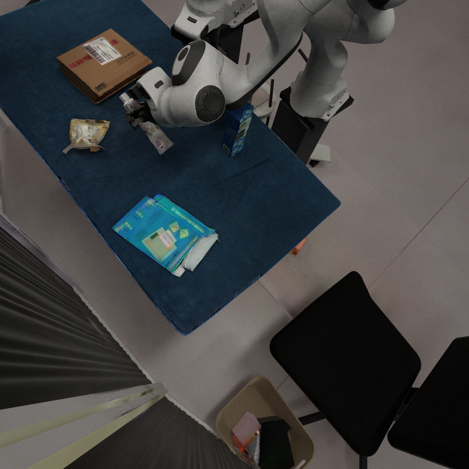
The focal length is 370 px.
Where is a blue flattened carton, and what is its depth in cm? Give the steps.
Pixel: (166, 243)
Endpoints: (133, 207), (202, 258)
Span in the image = √((202 - 133)² + (258 - 207)²) = 86 px
True span ≈ 23.6 cm
Distance from the camera = focal length · true span / span in the image = 370 · 23.6 / 86 = 101.5 cm
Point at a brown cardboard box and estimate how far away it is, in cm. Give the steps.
Pixel: (111, 59)
Endpoints: (72, 83), (132, 45)
Span in the image = √((132 - 72)² + (83 - 45)²) = 71 px
True span ≈ 21.8 cm
Distance from the camera = focal length · true span / span in the image = 370 · 21.8 / 71 = 113.6 cm
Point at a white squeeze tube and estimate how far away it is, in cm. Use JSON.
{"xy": [154, 128], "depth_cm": 98.9}
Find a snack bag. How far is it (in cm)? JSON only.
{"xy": [83, 131], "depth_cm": 102.8}
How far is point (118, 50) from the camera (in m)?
1.13
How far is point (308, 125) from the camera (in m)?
1.24
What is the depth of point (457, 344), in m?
1.12
